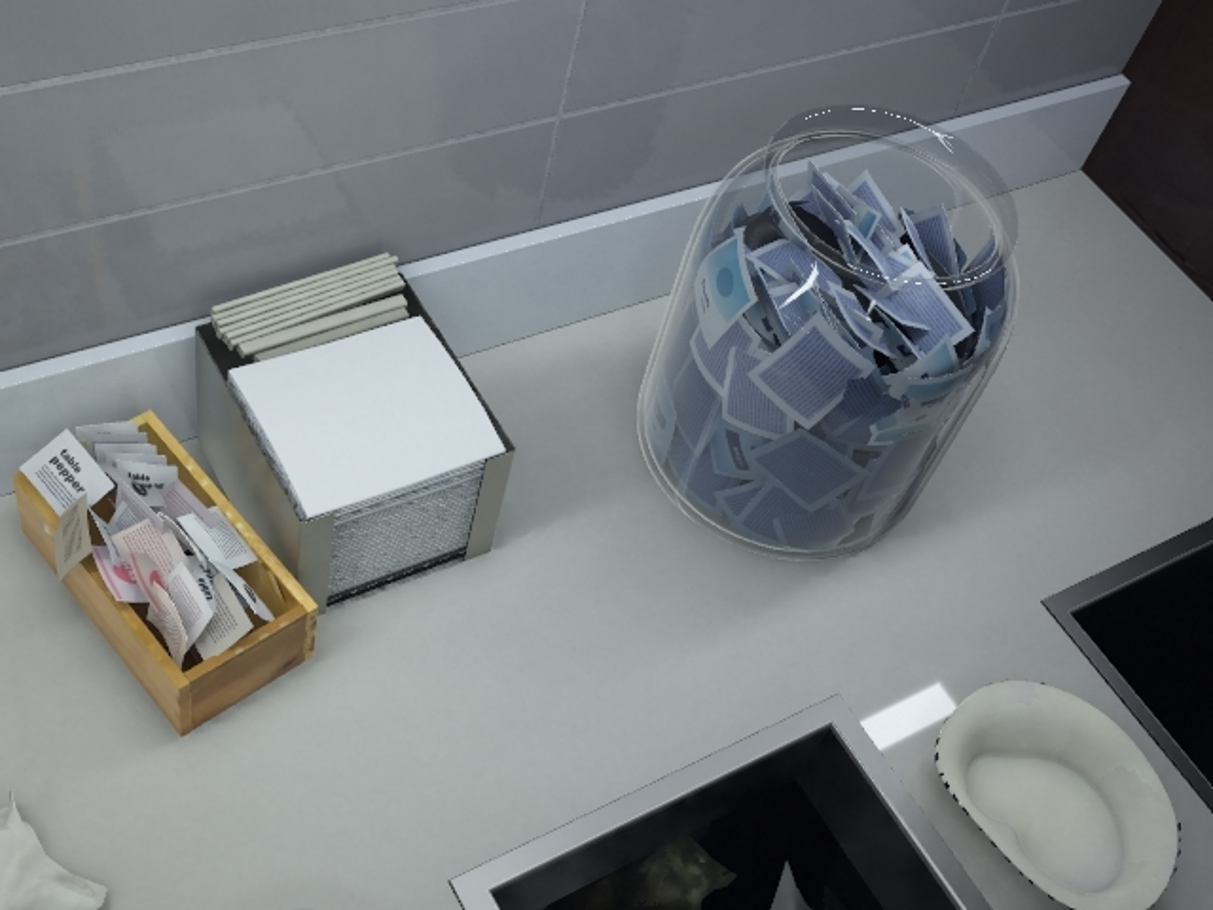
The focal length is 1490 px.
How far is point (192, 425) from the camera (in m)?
0.998
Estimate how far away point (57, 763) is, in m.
0.851
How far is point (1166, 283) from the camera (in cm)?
131.8
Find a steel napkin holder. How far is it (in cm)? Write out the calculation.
Pixel: (395, 446)
Edges: (258, 292), (431, 568)
Apparent size = sqrt((431 - 258)^2 + (568 - 292)^2) = 326 px
True size ≈ 20.8 cm
Distance = focal length * true size / apparent size = 1490 * 20.8 / 326 = 95.1 cm
